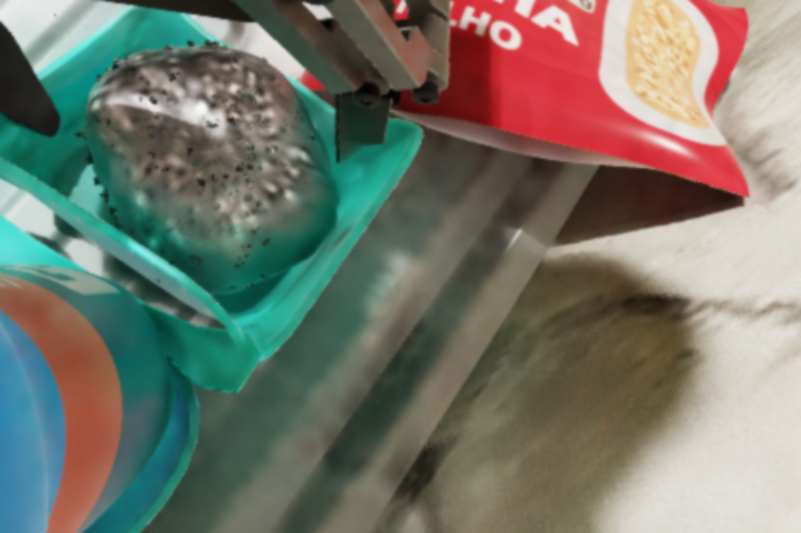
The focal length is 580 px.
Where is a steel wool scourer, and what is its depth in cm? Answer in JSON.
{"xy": [202, 178], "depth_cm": 17.7}
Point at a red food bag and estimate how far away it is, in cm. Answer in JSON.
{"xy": [555, 16], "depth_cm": 20.8}
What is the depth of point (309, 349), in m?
0.228
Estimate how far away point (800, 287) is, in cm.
13.7
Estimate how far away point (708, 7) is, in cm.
23.1
